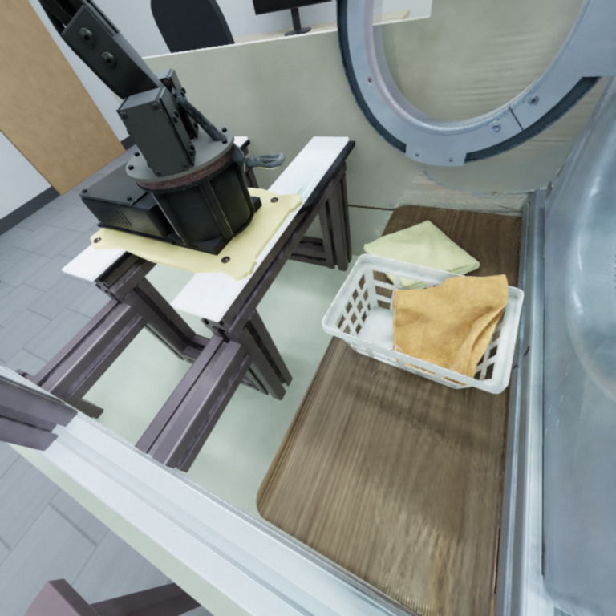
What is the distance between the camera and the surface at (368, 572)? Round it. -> 0.20 meters.
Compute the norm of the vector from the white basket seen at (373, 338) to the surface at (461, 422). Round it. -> 0.11 meters.
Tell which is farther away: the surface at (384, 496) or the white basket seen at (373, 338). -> The white basket seen at (373, 338).
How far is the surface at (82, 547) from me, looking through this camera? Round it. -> 1.01 meters.
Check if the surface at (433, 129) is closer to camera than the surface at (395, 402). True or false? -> False.
